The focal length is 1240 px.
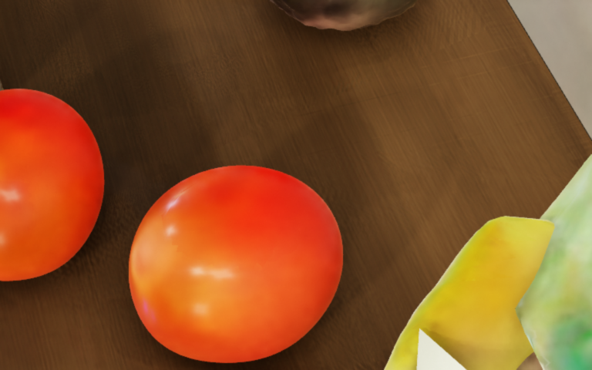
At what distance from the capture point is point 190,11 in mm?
498

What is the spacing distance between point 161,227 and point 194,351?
0.134 ft

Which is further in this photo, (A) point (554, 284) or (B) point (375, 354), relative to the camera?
(B) point (375, 354)

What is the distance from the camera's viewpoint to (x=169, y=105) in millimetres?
467

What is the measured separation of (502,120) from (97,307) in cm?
16.7

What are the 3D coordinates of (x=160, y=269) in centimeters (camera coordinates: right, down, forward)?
(-4.0, 2.5, 36.7)

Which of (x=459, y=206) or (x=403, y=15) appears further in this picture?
(x=403, y=15)

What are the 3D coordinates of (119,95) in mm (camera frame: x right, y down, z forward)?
(-67, -34, 470)

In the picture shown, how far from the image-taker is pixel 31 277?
40.7cm

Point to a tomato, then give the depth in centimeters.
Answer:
[234,257], 36.1 centimeters

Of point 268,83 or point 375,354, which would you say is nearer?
point 375,354

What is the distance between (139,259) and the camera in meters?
0.374

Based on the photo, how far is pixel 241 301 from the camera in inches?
14.35

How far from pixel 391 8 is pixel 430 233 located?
0.091 meters

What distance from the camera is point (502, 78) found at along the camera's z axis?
0.481 metres

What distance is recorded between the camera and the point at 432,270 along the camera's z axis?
0.426 meters

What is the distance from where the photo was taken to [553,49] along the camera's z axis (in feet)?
2.389
